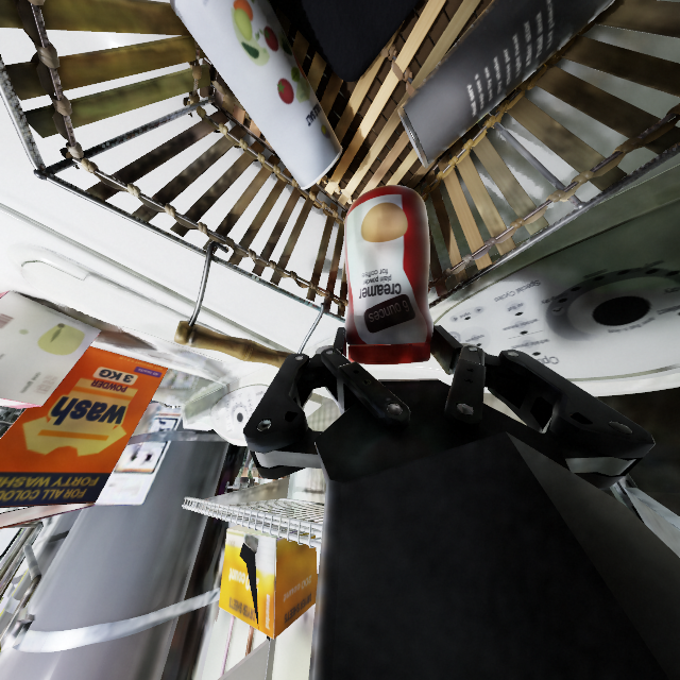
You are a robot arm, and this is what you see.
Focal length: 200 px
Please verify whether the lens is less than 11 inches from the white cylinder @ (293,131). Write 1 for yes and 0 for no.
1

Determine whether the red-lidded container @ (393,253) is positioned at a distance of less than 2.7 inches from the camera. Write 1 for yes and 0 for no.
0

Is the slatted basket @ (29,74) more distant from the camera than 2 inches? Write 1 for yes and 0 for no.
1

Please report the distance between the lens and the dark grey cylinder @ (545,28). Roughly is fine.
4 inches

What distance separates the point at (642,366) from the camera? Roughly is fine.
7 inches

Which of the point at (264,578) or the point at (186,515) is the shorter distance from the camera?
the point at (264,578)

